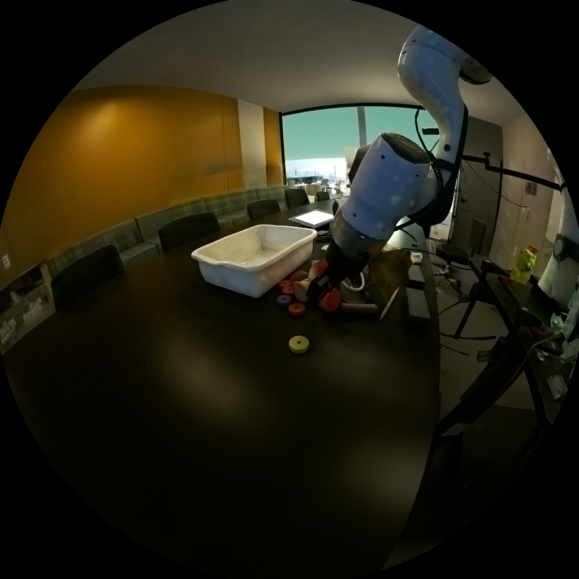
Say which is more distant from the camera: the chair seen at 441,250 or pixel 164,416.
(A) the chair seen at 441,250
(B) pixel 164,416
(A)
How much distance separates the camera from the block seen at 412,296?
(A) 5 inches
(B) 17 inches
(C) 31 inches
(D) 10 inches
(B)
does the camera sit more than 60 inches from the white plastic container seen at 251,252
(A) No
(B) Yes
(A)
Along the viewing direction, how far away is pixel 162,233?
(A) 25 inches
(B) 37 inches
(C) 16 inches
(B)
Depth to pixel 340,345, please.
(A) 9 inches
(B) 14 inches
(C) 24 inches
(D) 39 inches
(B)
